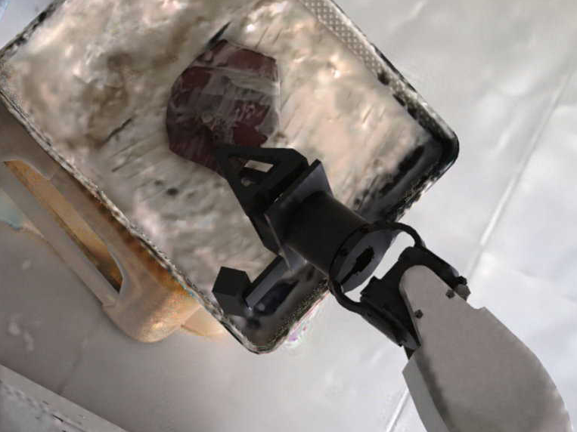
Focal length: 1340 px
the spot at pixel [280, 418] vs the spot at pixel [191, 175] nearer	The spot at pixel [191, 175]
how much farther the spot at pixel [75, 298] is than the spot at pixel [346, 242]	0.58 m
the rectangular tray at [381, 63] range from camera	1.22 m
